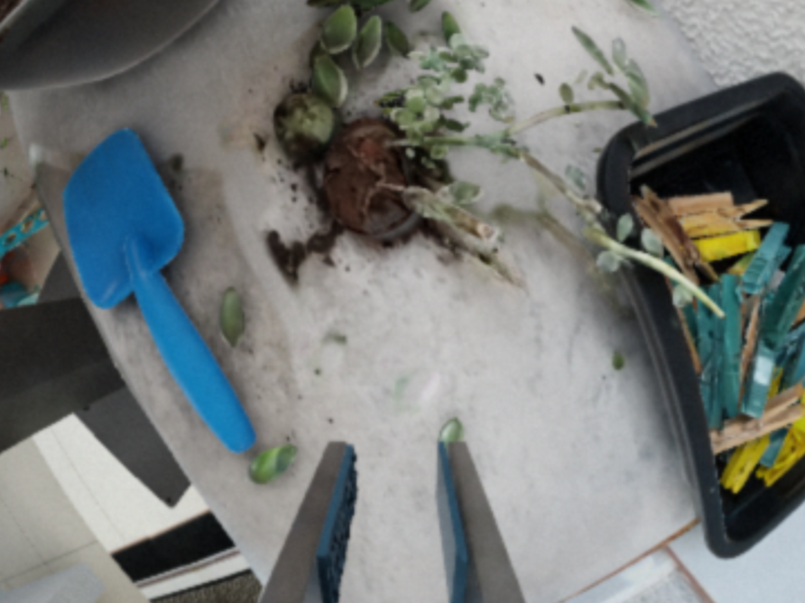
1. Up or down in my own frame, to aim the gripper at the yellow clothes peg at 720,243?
up
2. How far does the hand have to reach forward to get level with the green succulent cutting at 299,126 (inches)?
~3.0 in
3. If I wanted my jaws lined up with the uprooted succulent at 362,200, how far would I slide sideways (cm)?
left: 1.5 cm
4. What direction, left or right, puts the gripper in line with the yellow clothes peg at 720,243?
right
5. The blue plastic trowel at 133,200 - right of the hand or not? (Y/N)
N
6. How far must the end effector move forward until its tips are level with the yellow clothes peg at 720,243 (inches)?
~2.3 in
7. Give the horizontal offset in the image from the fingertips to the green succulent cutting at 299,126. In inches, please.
left: 1.8 in
